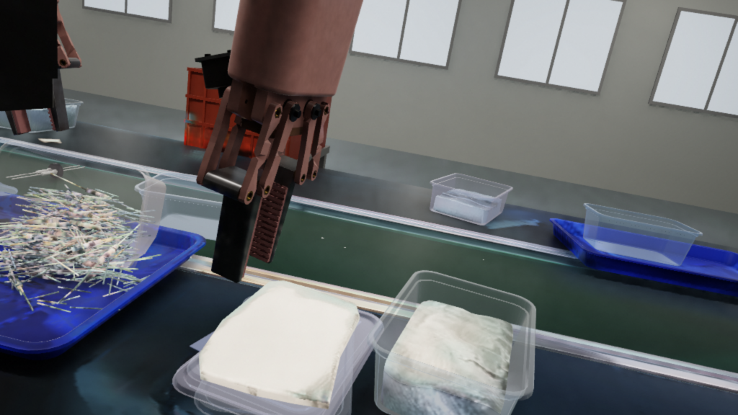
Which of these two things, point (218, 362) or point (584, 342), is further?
point (584, 342)

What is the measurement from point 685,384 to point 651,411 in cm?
9.1

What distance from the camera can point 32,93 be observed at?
15.7 cm

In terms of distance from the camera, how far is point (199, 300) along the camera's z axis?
52.3 centimetres

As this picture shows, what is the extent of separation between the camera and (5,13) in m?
0.14

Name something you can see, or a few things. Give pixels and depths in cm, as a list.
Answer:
- clear tub (627, 230): 90.6 cm

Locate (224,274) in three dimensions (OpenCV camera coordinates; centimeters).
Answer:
(-9.0, 4.2, 30.3)

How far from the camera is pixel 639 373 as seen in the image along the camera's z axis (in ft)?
1.73

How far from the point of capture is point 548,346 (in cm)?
54.2

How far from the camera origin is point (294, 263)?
673mm

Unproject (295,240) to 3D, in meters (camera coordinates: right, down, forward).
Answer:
(-0.115, 0.051, 0.760)

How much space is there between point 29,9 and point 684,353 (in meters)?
0.72

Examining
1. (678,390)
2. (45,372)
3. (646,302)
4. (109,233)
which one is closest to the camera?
(45,372)

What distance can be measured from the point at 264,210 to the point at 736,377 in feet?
1.85

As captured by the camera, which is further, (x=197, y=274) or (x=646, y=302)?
(x=646, y=302)

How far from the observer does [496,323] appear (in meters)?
0.50

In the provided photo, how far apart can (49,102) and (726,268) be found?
3.835ft

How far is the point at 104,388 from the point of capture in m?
0.37
